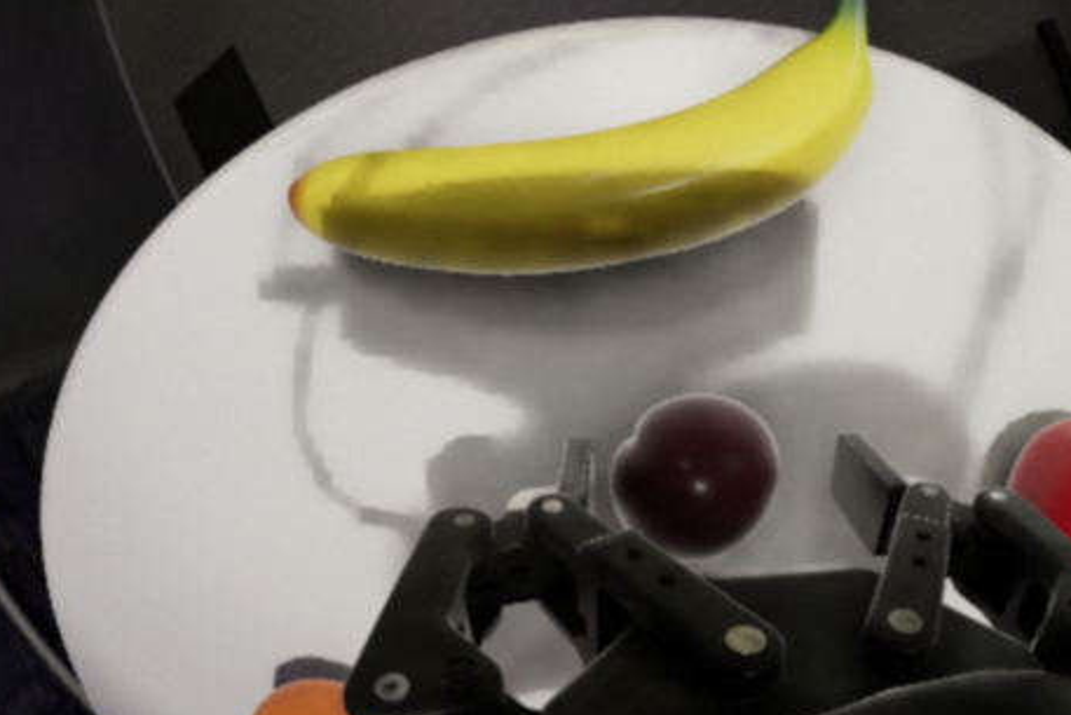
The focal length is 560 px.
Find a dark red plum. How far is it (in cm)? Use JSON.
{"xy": [685, 477], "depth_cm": 13.9}
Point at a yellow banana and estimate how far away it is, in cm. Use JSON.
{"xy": [556, 226], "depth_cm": 12.9}
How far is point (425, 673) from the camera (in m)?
0.07
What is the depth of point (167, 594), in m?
0.21
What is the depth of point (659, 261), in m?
0.17
